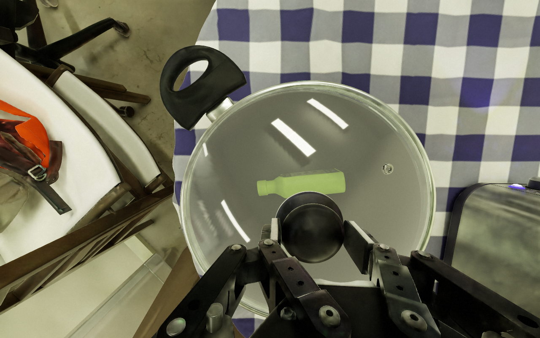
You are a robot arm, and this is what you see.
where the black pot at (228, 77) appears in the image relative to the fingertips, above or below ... above
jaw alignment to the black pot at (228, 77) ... left: 7 centimetres, up: 13 centimetres
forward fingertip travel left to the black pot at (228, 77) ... 4 centimetres
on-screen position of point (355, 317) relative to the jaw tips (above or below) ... below
